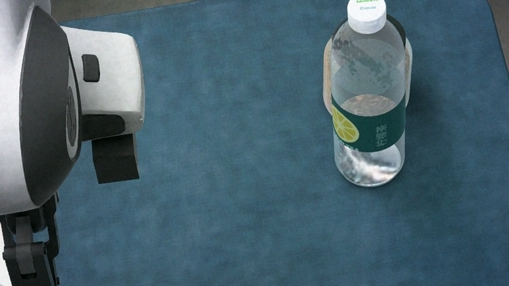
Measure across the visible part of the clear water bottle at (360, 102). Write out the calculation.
Real span ≈ 6.3 cm
Edge pixels: (332, 102), (405, 102)
Span in the image = 405 - 332 = 73 px
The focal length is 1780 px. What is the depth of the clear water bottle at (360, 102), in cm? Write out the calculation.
Depth = focal length * real span / span in the image = 1780 * 6.3 / 73 = 153.6 cm
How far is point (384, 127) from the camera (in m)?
1.522
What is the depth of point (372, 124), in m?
1.514
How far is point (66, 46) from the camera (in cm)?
95.8
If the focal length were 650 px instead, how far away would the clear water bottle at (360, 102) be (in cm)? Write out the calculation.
Depth = focal length * real span / span in the image = 650 * 6.3 / 73 = 56.1 cm
